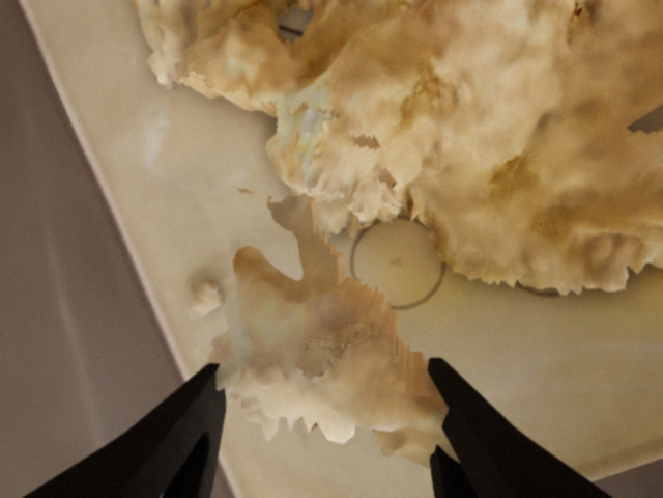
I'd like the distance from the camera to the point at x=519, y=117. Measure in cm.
17.5 cm
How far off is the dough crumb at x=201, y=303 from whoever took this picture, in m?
0.240 m
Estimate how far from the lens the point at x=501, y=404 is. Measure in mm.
213 mm
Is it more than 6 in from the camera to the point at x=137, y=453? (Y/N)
N
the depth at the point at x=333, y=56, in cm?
19.6 cm
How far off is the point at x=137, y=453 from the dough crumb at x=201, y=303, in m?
0.172 m
